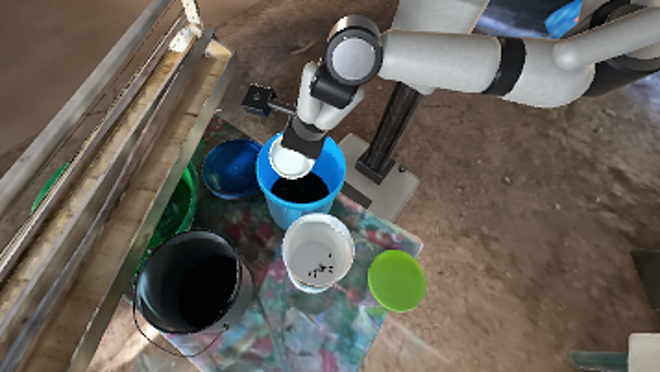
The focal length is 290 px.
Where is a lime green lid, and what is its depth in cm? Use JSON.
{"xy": [407, 291], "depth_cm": 67.6}
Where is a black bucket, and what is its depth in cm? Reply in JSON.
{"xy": [209, 297], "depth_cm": 64.4}
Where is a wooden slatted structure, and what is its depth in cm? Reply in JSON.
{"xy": [34, 371], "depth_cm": 47.6}
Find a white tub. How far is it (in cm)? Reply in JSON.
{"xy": [331, 237], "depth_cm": 66.4}
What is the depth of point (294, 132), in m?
0.46
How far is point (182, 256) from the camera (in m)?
0.59
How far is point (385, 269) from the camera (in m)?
0.70
